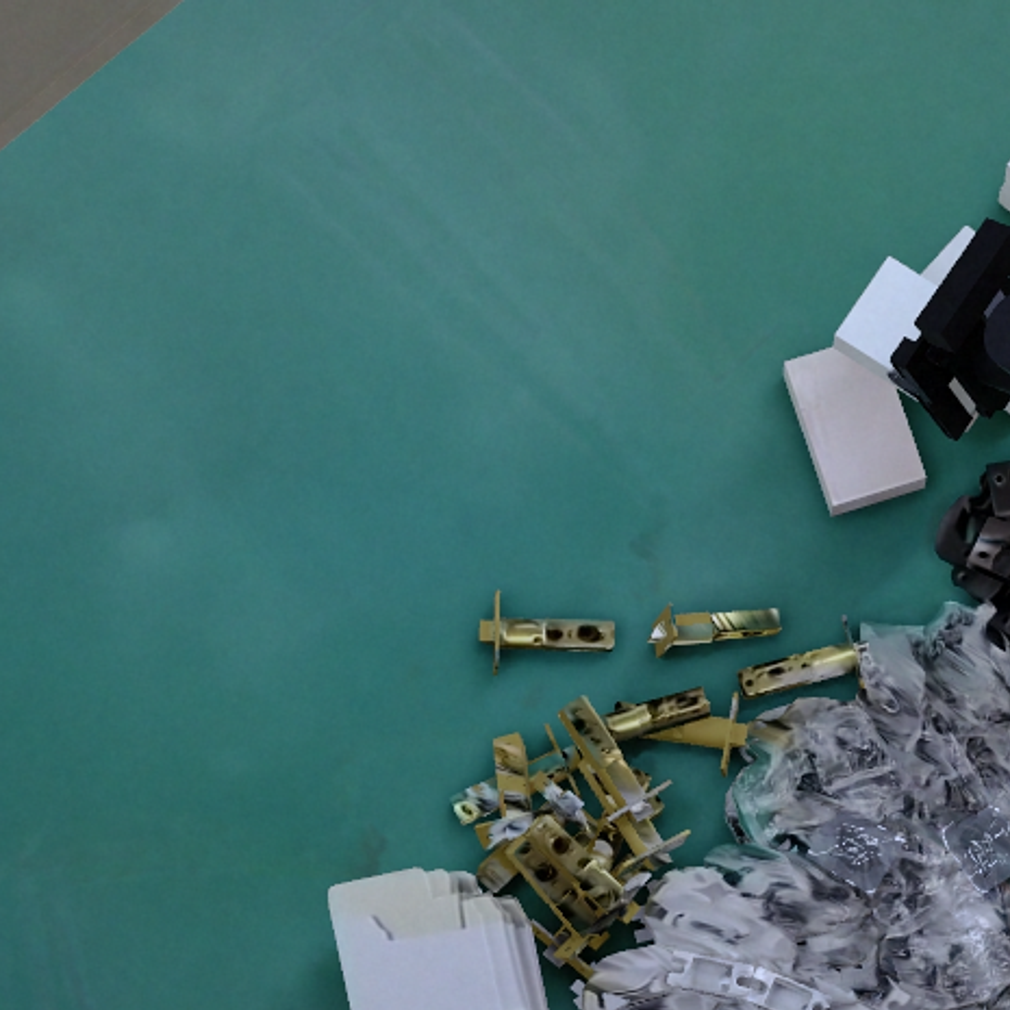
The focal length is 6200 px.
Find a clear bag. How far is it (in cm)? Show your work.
Position in the image: (1004, 856)
Edges: (966, 819), (1007, 878)
Size in the image = √((1007 - 966)² + (878 - 819)²) = 72 px
Physical size ≈ 5.1 cm
Depth = focal length × physical size / size in the image = 6200 × 5.1 / 72 = 439.2 cm
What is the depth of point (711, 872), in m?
4.358
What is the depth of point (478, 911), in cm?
427.0
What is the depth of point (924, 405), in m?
4.322
